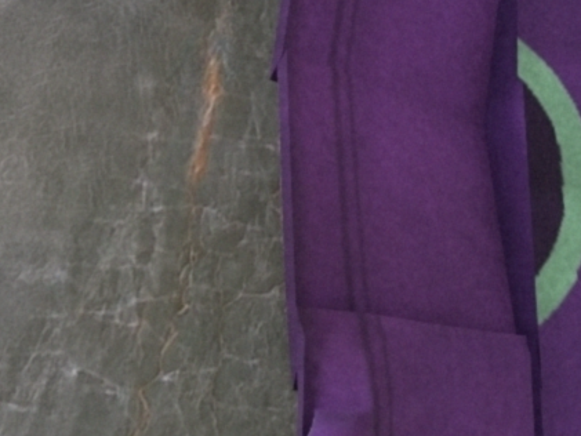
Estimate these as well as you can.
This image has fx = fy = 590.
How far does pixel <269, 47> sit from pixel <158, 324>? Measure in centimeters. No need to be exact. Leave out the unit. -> 12
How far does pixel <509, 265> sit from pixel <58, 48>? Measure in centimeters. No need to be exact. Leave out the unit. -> 19
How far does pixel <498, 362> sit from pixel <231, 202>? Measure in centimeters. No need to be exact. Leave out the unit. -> 12
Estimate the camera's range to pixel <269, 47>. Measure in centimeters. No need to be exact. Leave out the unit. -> 25
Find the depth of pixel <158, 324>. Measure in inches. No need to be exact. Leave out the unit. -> 8
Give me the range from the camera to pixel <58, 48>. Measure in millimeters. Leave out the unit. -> 238
